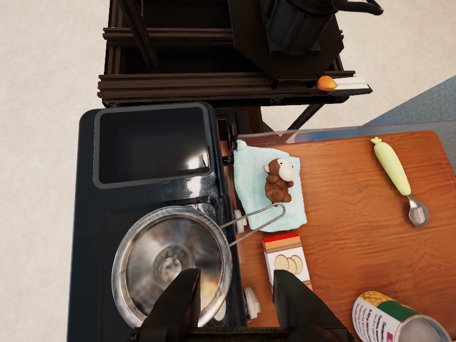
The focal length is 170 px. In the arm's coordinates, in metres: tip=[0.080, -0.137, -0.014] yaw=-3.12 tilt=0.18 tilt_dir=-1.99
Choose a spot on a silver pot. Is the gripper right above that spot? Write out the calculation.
Silver pot: at (255, 230)
Where the gripper would land: (228, 258)
Error right in the picture ≈ 0.023 m
Error up in the picture ≈ 0.034 m
Picture right, in the arm's axes = (cos(yaw), sin(yaw)) = (cos(-3.12), sin(-3.12)) = (-1.000, -0.022)
Picture up, in the arm's axes = (-sin(yaw), cos(yaw)) = (0.022, -1.000)
Move = error right × picture right + error up × picture up = 0.023 × (-1.000, -0.022) + 0.034 × (0.022, -1.000) = (-0.022, -0.035) m
Target = tip + move = (0.080, -0.137) + (-0.022, -0.035) = (0.058, -0.172) m
Distance to move = √((-0.022)² + (-0.035)²) = 0.041 m
Lined up (within 0.02 m)? 0.041 ≥ 0.02, so no
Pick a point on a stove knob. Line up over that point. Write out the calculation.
Stove knob: at (252, 298)
Where the gripper would land: (228, 258)
Error right in the picture ≈ 0.029 m
Error up in the picture ≈ -0.047 m
Picture right, in the arm's axes = (cos(yaw), sin(yaw)) = (cos(-3.12), sin(-3.12)) = (-1.000, -0.022)
Picture up, in the arm's axes = (-sin(yaw), cos(yaw)) = (0.022, -1.000)
Move = error right × picture right + error up × picture up = 0.029 × (-1.000, -0.022) + (-0.047) × (0.022, -1.000) = (-0.030, 0.046) m
Target = tip + move = (0.080, -0.137) + (-0.030, 0.046) = (0.050, -0.091) m
Distance to move = √((-0.030)² + 0.046²) = 0.055 m
Lined up before moving (within 0.02 m)? 0.055 ≥ 0.02, so no
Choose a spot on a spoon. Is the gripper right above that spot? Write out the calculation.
Spoon: at (418, 209)
Where the gripper would land: (228, 258)
Error right in the picture ≈ 0.285 m
Error up in the picture ≈ 0.053 m
Picture right, in the arm's axes = (cos(yaw), sin(yaw)) = (cos(-3.12), sin(-3.12)) = (-1.000, -0.022)
Picture up, in the arm's axes = (-sin(yaw), cos(yaw)) = (0.022, -1.000)
Move = error right × picture right + error up × picture up = 0.285 × (-1.000, -0.022) + 0.053 × (0.022, -1.000) = (-0.284, -0.059) m
Target = tip + move = (0.080, -0.137) + (-0.284, -0.059) = (-0.204, -0.196) m
Distance to move = √((-0.284)² + (-0.059)²) = 0.290 m
Lined up (within 0.02 m)? 0.290 ≥ 0.02, so no
